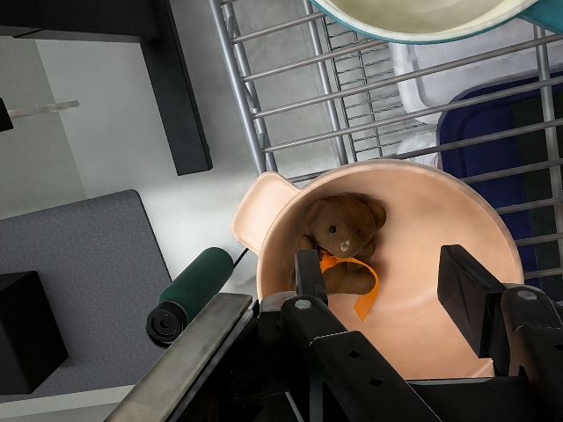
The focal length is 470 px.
Operator: Depth of the small brown teddy bear at <346, 243> from the viewer? Roughly is fine.
Robot: 23 cm
Operator: which is deeper the surface at <412, 336> or the surface at <163, 1>
Robot: the surface at <163, 1>
Operator: If I'm looking through this camera, how far away is the surface at <94, 357>? Roughly is fine.
Robot: 129 cm
Operator: Estimate the camera's range to the surface at <526, 42>. Roughly is fine.
Robot: 22 cm
